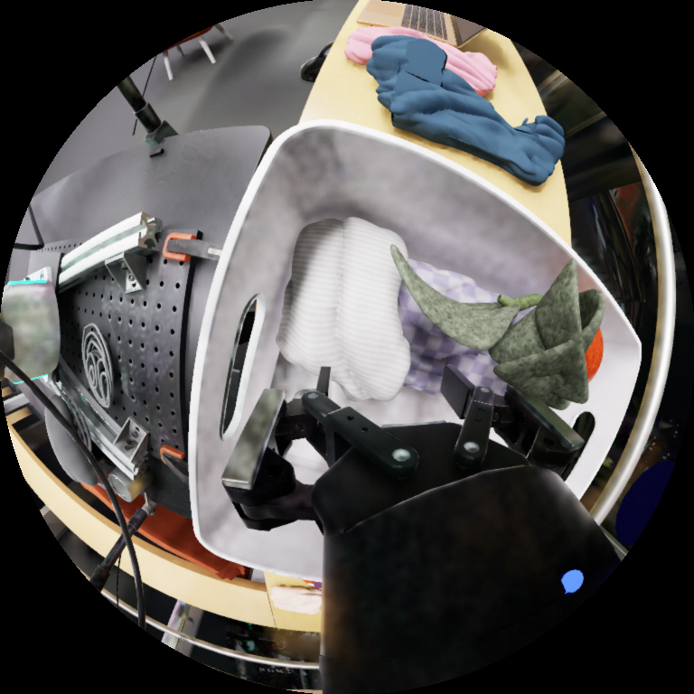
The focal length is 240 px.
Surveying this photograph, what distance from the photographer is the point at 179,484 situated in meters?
0.27

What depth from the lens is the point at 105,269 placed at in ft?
0.62

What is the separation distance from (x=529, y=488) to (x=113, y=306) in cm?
39.2

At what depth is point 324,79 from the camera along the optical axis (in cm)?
19.1

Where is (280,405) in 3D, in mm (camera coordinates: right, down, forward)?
(-30, 26, 104)

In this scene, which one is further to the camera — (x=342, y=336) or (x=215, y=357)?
(x=342, y=336)

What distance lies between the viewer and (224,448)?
5.76 inches

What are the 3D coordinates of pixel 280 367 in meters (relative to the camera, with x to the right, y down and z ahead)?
(-0.072, 0.022, 0.255)

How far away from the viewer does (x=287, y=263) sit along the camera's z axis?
0.564 feet

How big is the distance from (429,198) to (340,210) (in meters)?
0.08

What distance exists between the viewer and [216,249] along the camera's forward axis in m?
0.17

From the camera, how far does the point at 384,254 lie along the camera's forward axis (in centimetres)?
16.4

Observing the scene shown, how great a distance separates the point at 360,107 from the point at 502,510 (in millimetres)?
390

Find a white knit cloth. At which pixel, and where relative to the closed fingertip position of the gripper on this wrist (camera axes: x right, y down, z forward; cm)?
[348,265], offset (-2.8, -7.8, -0.6)

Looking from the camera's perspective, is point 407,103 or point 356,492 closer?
point 356,492

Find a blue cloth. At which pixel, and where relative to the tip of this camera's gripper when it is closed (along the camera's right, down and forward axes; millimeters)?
(408, 81), offset (45, -338, -19)

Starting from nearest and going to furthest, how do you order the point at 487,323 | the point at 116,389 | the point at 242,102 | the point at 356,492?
the point at 356,492 → the point at 487,323 → the point at 116,389 → the point at 242,102

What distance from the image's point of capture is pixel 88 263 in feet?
0.51

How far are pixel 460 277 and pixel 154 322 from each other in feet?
1.06
